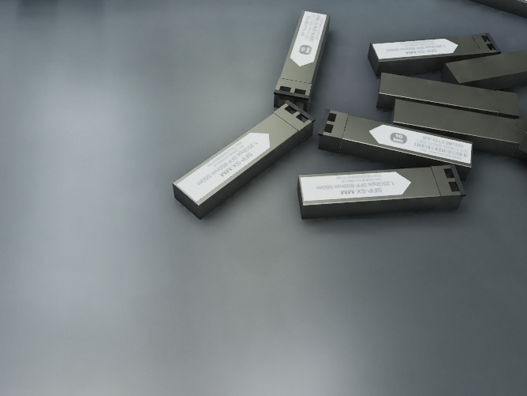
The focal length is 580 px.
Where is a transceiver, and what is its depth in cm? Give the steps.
Pixel: (428, 149)
Opposite edges: (319, 128), (471, 162)
Size in the image = √((471 − 319)² + (162 − 128)²) = 156 px
True size ≈ 5.7 cm
Distance = focal length × true size ÷ size in the image = 580 × 5.7 ÷ 156 = 21.2 cm
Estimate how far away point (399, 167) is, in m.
0.219
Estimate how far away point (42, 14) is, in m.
0.261
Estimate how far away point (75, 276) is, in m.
0.178
